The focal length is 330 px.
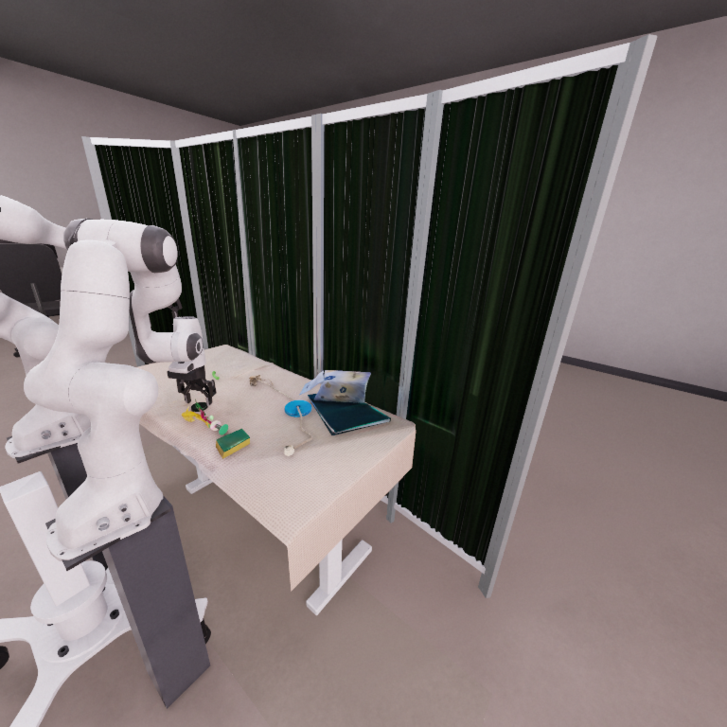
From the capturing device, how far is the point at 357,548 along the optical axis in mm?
1503

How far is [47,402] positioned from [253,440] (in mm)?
542

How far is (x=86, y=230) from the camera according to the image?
69.6 centimetres

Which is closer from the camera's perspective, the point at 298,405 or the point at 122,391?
the point at 122,391

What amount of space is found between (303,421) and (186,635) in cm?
71.6

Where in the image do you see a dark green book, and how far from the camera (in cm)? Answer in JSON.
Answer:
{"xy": [335, 416], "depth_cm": 122.8}

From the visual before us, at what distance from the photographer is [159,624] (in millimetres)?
901

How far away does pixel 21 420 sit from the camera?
3.282 ft

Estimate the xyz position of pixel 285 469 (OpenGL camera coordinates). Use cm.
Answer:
(-23.1, -31.5, -96.9)

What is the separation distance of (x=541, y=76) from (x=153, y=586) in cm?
163.0

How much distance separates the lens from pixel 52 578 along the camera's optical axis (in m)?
0.903

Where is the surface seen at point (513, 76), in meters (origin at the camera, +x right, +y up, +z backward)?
(0.391, 0.749, -0.856)

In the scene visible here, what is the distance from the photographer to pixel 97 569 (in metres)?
1.035

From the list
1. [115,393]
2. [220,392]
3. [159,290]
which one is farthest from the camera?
[220,392]

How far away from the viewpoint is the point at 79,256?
627 mm

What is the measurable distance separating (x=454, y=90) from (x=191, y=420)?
1.351 m

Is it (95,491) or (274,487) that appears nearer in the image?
(95,491)

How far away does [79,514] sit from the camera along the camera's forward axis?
702mm
